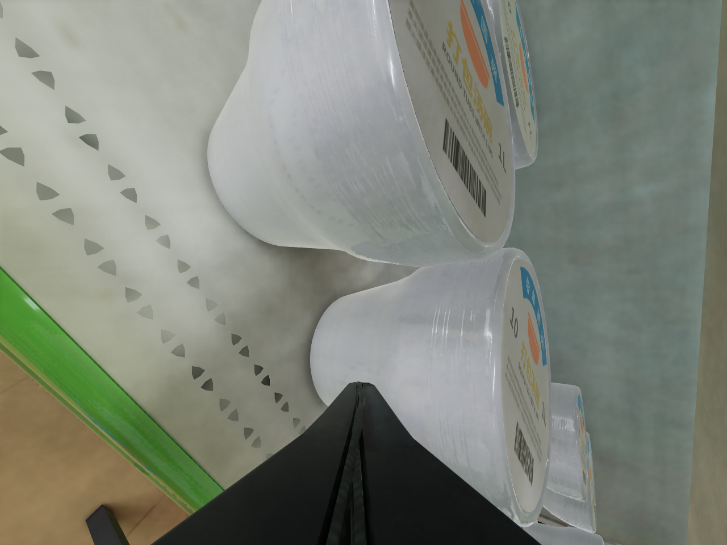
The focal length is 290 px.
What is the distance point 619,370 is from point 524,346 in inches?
16.94

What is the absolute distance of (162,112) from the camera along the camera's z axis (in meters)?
0.150

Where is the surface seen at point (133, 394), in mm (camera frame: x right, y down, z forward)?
(-105, 56, 132)

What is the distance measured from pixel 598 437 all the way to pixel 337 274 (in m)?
0.615

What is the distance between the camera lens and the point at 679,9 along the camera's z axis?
9.46 inches

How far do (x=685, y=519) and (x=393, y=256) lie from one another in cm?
85.0

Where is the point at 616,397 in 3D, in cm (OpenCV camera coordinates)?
(40.9, 20.1, 46.5)

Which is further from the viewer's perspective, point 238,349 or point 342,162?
point 238,349

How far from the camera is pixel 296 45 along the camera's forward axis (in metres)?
0.078

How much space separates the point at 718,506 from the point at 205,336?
593 millimetres

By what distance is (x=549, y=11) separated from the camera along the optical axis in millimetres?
277

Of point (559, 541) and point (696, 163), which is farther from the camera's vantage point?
point (559, 541)

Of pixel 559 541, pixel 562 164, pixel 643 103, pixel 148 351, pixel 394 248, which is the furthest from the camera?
pixel 559 541

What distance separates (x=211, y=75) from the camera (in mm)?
172

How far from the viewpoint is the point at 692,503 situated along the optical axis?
46.4 centimetres

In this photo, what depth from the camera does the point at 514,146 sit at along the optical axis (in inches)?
7.95

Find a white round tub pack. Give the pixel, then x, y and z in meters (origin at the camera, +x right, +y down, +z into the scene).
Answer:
(330, 83), at (-0.009, -0.049, 0.075)

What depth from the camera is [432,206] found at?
8.3 cm
